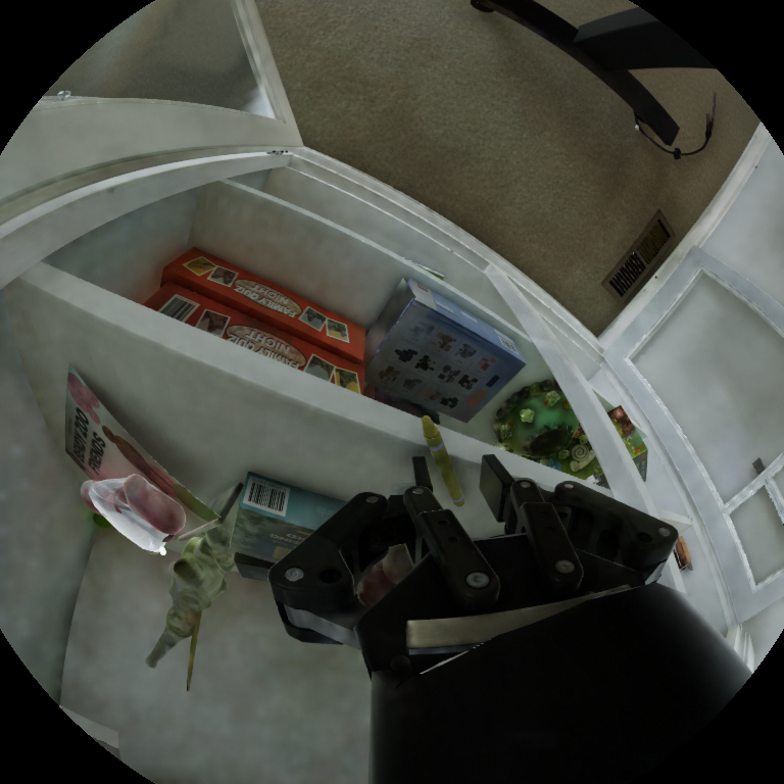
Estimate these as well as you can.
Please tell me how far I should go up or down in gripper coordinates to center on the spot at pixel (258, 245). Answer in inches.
Up: 7.6 in
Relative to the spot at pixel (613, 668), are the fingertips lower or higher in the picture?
Higher
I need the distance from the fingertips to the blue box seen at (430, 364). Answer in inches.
10.0 in
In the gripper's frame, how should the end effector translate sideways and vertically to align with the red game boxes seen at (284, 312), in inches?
Left: 6.4 in and up: 4.0 in
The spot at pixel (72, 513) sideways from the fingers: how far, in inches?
Left: 15.9 in
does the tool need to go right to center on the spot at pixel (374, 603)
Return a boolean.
False
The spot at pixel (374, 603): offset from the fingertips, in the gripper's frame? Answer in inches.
Left: 2.0 in, down: 7.2 in and forward: 2.5 in
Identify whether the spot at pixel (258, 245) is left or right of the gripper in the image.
Left
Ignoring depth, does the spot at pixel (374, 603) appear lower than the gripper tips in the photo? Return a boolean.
True
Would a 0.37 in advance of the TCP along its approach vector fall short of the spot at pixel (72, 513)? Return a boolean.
True
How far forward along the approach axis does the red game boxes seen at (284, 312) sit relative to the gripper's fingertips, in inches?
8.3 in
